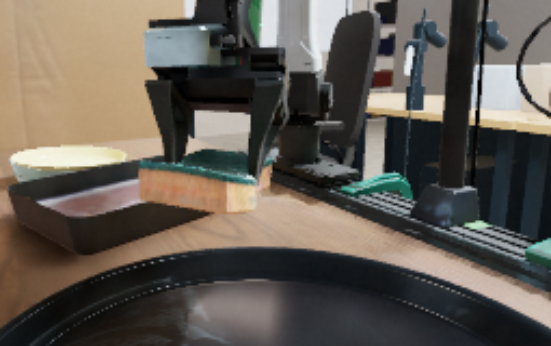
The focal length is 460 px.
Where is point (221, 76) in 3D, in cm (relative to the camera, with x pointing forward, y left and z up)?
(33.2, 4.1, 6.9)

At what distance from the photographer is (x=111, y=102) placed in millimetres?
1080

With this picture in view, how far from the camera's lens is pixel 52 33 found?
977 millimetres

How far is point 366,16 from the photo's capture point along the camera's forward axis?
6.240ft

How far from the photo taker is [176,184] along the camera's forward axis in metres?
0.285

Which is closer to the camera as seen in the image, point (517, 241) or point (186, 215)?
point (517, 241)

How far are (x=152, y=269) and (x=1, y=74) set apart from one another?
0.801m

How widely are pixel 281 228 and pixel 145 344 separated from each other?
0.862 ft

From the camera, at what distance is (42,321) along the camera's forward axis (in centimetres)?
30.1

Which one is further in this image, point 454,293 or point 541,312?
point 541,312

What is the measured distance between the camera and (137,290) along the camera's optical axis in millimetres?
368

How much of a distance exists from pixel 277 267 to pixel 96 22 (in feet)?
2.817

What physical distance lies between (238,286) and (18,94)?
83.2 cm

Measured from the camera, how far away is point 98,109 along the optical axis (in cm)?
106.5

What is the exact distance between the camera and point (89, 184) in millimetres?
617

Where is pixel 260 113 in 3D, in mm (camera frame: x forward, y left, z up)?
(329, 13, 42)

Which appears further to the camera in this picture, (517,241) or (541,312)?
(517,241)
